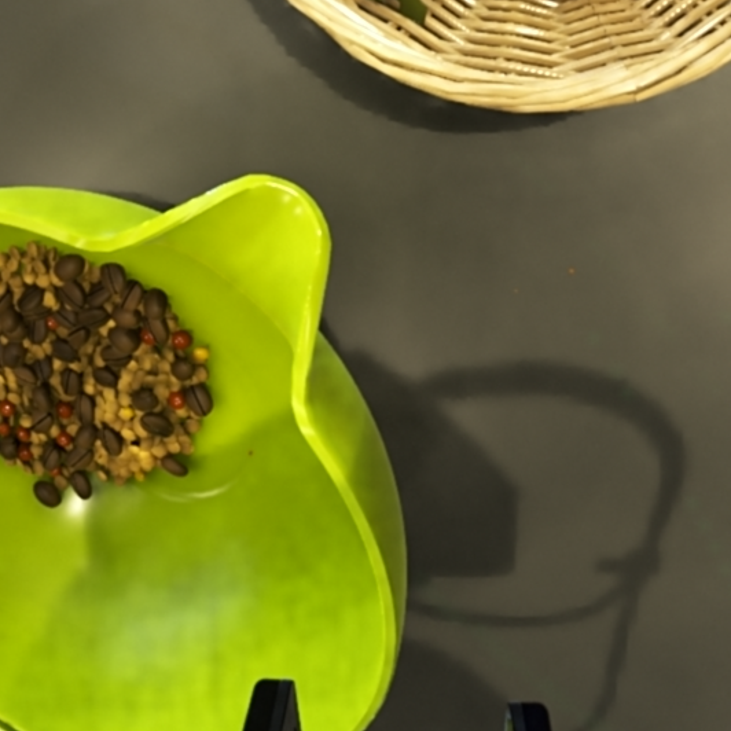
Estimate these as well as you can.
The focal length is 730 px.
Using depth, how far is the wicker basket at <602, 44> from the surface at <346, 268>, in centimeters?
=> 11
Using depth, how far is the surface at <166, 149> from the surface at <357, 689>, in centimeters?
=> 17
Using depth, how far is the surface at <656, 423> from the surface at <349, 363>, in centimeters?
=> 10
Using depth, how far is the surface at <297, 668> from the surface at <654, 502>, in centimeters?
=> 13
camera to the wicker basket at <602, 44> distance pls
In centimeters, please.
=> 15
